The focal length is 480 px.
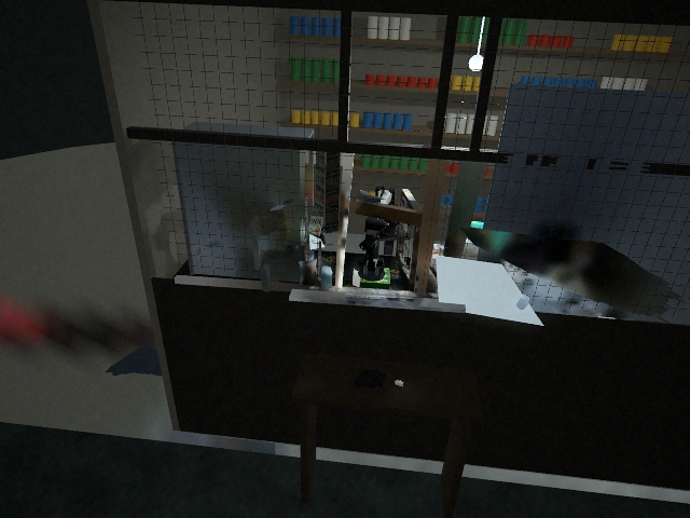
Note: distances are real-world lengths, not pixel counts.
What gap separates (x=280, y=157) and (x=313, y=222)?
30.7 cm

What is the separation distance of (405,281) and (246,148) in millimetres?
907

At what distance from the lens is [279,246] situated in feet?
6.887

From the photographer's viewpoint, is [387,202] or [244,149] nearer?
[244,149]

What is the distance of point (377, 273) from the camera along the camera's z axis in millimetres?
2206

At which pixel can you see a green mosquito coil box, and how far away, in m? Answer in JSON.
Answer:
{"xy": [385, 285], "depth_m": 2.149}

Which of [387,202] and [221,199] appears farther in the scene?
[387,202]

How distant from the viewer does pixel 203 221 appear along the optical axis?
2.076 metres

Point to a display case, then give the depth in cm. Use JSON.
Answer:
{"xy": [270, 159], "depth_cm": 191.2}

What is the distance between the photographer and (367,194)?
1924 millimetres

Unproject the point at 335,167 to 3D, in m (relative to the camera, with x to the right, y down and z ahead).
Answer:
(-0.036, -0.359, 1.907)

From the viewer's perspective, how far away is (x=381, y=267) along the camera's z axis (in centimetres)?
209.2

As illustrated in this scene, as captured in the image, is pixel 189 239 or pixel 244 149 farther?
pixel 189 239

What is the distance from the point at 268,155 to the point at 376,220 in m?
0.520

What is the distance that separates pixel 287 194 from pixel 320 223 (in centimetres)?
18.3

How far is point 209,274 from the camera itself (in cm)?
220.6

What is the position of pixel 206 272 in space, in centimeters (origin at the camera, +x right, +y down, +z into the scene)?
(-63.0, 6.1, 220.2)

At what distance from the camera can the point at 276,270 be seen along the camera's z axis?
215.9 cm

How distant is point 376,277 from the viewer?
2.173 m
